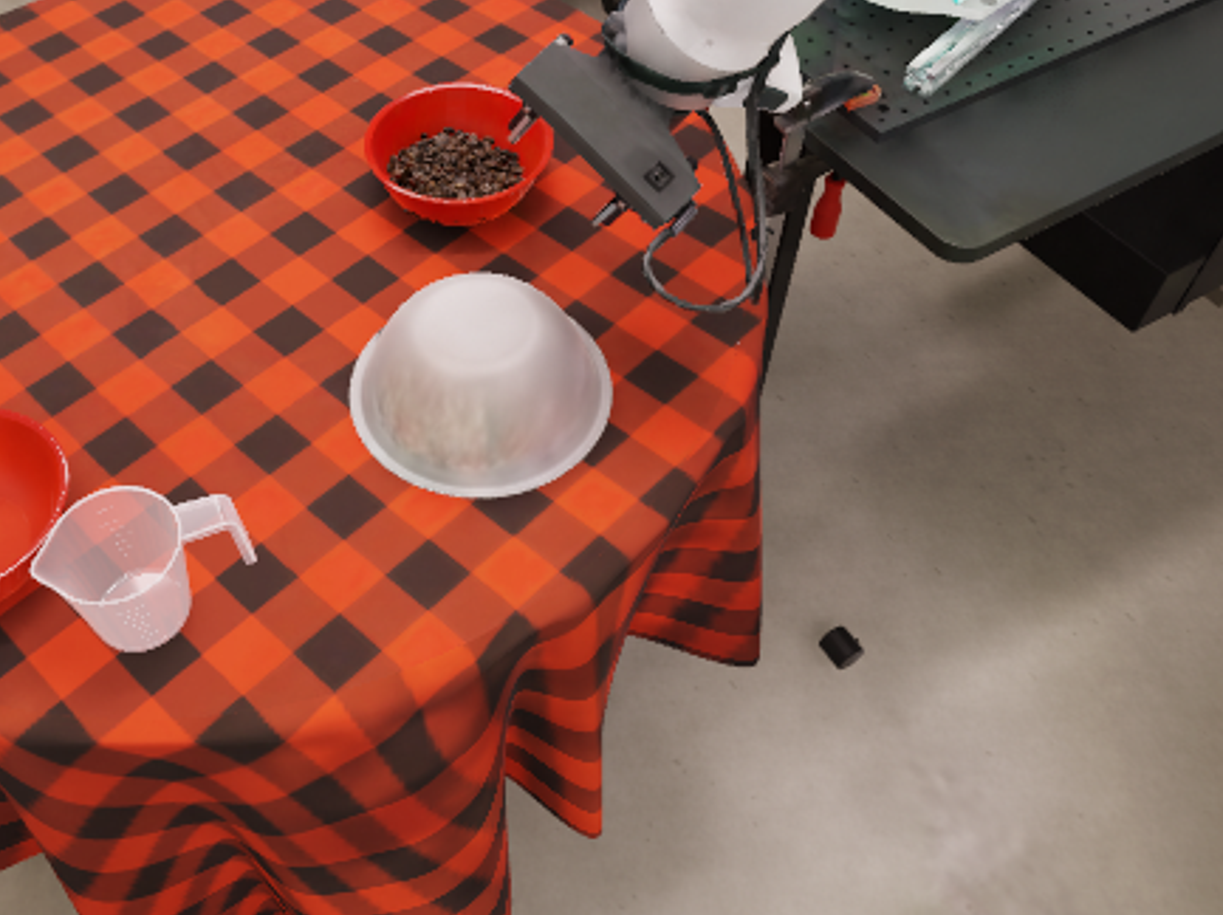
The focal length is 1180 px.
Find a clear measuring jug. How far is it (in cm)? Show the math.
Pixel: (142, 602)
Edges: (76, 612), (204, 497)
Span in pixels = sqrt((204 - 76)**2 + (612 - 497)**2) = 172 px
Actual span ~ 10.2 cm
Distance from the camera = focal length * actual span / span in pixels = 1180 * 10.2 / 172 = 70.0 cm
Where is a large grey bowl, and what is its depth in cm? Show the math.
Pixel: (509, 408)
Edges: (398, 475), (563, 310)
Span in pixels = sqrt((563 - 398)**2 + (475 - 310)**2) = 233 px
Actual span ~ 17.0 cm
Distance from the camera = focal length * actual span / span in pixels = 1180 * 17.0 / 233 = 86.1 cm
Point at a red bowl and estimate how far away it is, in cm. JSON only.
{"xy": [444, 100], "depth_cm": 107.1}
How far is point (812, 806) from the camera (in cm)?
140.6
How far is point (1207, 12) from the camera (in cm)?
115.4
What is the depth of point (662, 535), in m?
0.827
